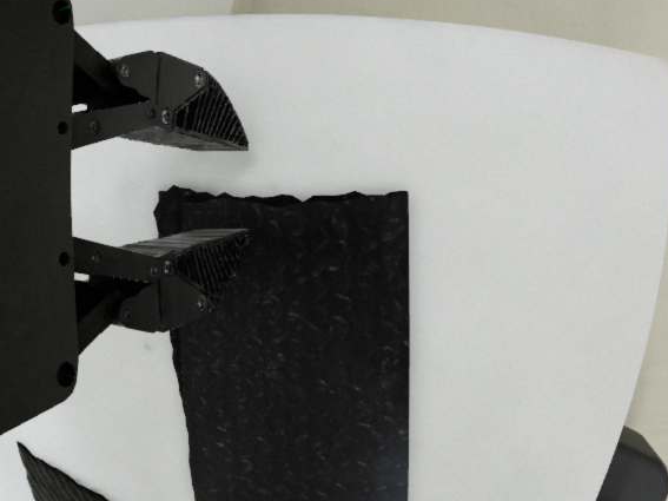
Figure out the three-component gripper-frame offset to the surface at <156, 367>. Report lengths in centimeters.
Left 7.0 cm, then down 10.8 cm, then forward 2.9 cm.
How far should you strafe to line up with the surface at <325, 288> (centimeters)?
Right 4.2 cm.
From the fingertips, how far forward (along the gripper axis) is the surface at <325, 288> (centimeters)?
About 2.1 cm.
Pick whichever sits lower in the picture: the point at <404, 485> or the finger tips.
The point at <404, 485>.
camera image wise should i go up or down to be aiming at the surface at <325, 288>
Down.
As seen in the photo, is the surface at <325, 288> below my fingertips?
Yes.
